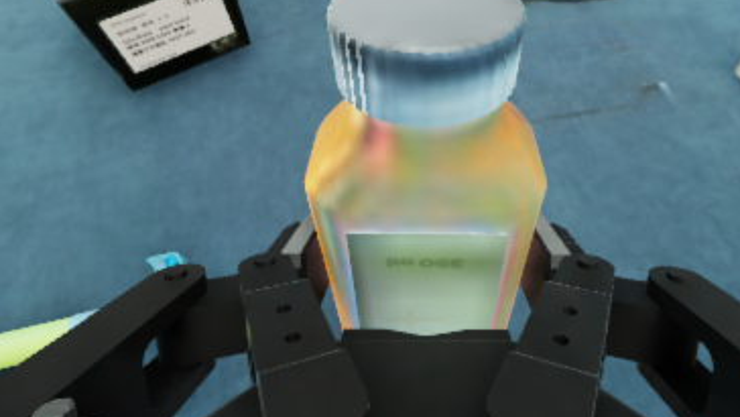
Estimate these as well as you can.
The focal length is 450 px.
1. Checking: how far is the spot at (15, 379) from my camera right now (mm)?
79 mm.
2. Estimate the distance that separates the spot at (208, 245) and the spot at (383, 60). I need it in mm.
242 mm.
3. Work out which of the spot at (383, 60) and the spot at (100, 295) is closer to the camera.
The spot at (383, 60).
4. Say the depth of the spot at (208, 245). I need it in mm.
292 mm.
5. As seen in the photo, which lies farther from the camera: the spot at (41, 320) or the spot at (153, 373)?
The spot at (41, 320).
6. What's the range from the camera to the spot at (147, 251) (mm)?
293 mm.
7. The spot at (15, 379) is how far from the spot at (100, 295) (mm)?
226 mm.
